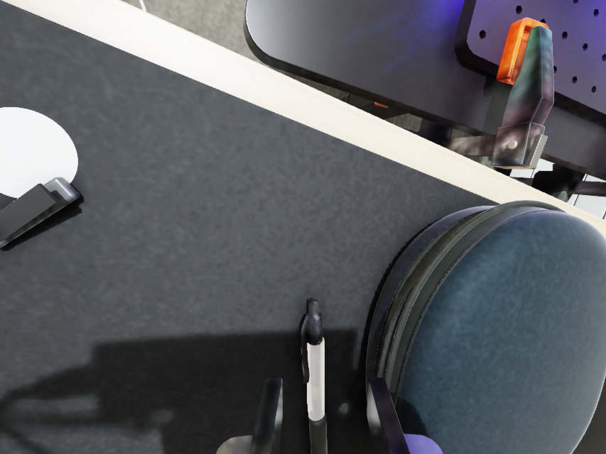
Query: Need depth of the pen @ (313,360) from the camera.
Result: 17.5 cm
Query: Camera-to-nail clipper @ (8,228) range?
Result: 12.2 cm
Query: Range to pixel (352,119)?
Result: 16.6 cm
Query: Estimate the camera's range to pixel (60,318).
Result: 14.5 cm
Query: Tell me the distance from the viewpoint to pixel (56,412).
Result: 15.3 cm
